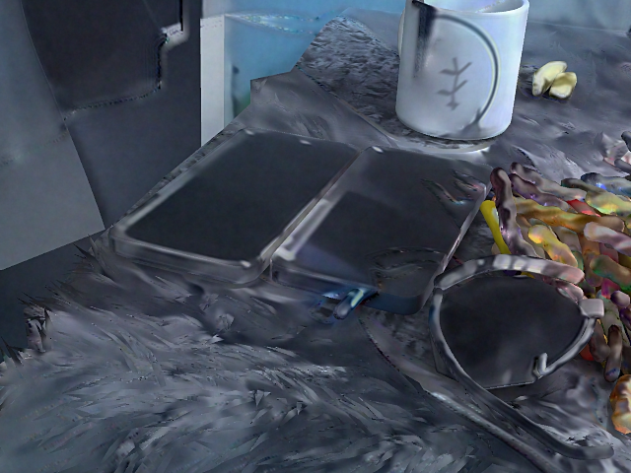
[INFO] lens-to-sunglasses at (490, 355) distance: 0.403m
[INFO] the white mug at (442, 86) camera range: 0.610m
[INFO] lens-to-pale yellow chunks at (543, 75) distance: 0.712m
[INFO] the black phone at (347, 256)/the spot at pixel (18, 371) farther from lens: the black phone at (347, 256)
[INFO] camera-to-spot at pixel (467, 183) distance: 0.547m
[INFO] the spot at pixel (532, 48) depth value: 0.811m
